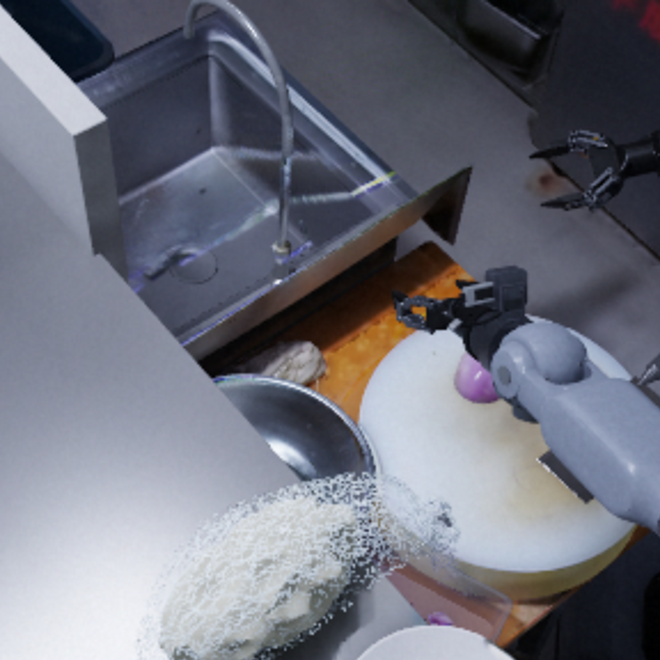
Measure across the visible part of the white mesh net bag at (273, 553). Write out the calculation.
True size ≈ 13.5 cm
Endpoints: (248, 504), (311, 625)
Size in the image = √((311 − 248)² + (625 − 504)²) = 136 px
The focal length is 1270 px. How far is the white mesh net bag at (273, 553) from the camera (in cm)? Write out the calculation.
Distance = focal length × true size ÷ size in the image = 1270 × 13.5 ÷ 136 = 126.1 cm
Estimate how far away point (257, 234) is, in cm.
219.4
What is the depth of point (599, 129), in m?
2.858
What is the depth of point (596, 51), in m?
2.732
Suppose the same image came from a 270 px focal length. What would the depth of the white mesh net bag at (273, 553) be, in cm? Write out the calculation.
Distance = focal length × true size ÷ size in the image = 270 × 13.5 ÷ 136 = 26.8 cm
